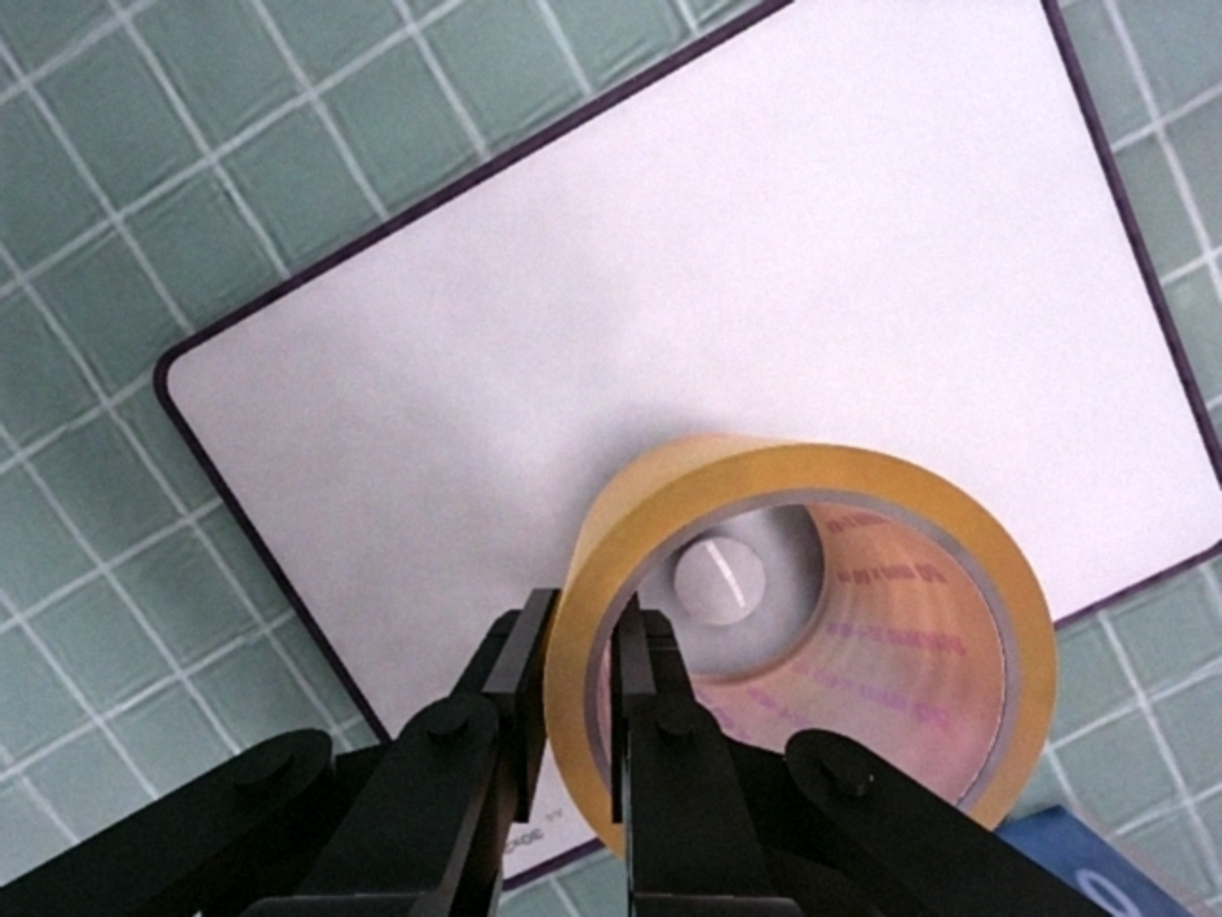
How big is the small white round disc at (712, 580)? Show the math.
True size ~ 2.9 cm
Endpoints: (674, 580), (765, 580)
Size in the image = 765 - 674 = 91 px
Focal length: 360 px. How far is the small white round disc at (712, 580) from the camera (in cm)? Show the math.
Distance from the camera = focal length * true size / size in the image = 360 * 2.9 / 91 = 11.5 cm
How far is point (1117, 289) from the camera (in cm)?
11.4
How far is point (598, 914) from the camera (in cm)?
14.4
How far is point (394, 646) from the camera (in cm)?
12.6
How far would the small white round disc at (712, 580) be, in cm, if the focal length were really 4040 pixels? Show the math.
Distance from the camera = focal length * true size / size in the image = 4040 * 2.9 / 91 = 128.7 cm
